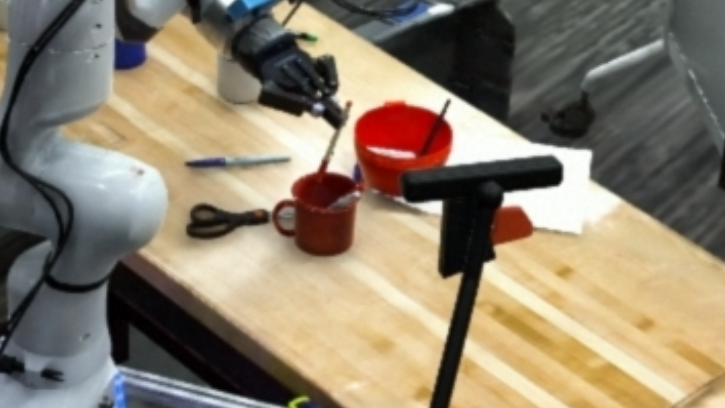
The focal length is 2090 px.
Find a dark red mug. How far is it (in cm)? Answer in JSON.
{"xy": [332, 224], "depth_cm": 272.8}
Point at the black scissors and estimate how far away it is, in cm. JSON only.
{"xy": [254, 218], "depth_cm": 278.5}
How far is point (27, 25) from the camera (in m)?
2.17
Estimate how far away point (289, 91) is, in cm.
266.0
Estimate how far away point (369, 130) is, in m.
2.93
